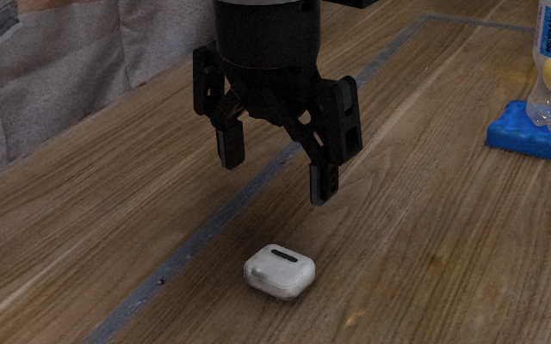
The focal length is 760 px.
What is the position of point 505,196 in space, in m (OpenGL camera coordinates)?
(0.227, -0.024, -0.752)

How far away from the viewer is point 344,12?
1246 mm

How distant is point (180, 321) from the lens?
612 mm

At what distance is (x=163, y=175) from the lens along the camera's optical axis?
0.81 m

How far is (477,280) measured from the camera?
64.2cm

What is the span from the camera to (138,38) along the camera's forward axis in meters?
1.04

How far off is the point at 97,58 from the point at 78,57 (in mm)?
33

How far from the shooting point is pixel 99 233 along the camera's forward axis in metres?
0.72

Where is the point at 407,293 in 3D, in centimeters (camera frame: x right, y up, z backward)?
(10.9, -10.1, -63.1)

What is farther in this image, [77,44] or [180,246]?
[77,44]

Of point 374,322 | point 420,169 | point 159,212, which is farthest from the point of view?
point 420,169

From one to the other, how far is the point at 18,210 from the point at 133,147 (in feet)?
0.52

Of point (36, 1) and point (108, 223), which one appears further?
point (36, 1)

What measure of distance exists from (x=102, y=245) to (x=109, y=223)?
3.7 cm

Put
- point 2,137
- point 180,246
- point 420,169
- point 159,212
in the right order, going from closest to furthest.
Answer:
point 180,246, point 159,212, point 420,169, point 2,137

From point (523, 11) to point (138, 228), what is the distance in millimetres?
784

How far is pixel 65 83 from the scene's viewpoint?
36.90 inches

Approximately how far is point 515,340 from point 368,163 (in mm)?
288

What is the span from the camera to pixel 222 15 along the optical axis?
1.685 ft

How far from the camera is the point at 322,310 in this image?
61.7cm

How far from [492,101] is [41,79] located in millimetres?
547

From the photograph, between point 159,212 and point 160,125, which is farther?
point 160,125

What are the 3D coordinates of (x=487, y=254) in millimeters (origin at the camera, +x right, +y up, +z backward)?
(187, -73, -673)
